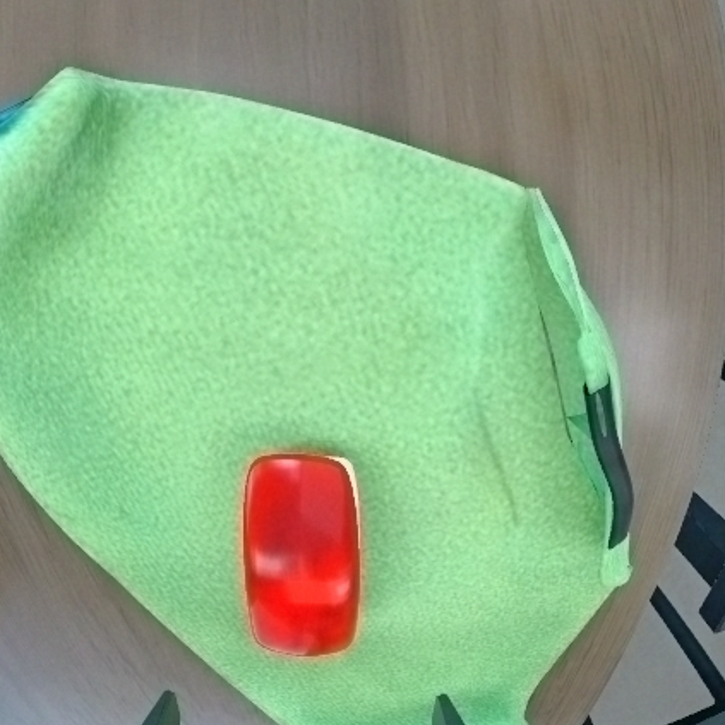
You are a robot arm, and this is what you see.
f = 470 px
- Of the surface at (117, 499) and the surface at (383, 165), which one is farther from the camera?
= surface at (117, 499)
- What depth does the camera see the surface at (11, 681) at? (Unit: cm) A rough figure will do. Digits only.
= 15
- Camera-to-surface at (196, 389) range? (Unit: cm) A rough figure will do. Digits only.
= 11
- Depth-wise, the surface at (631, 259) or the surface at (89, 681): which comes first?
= surface at (631, 259)
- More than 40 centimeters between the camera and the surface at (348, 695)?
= no
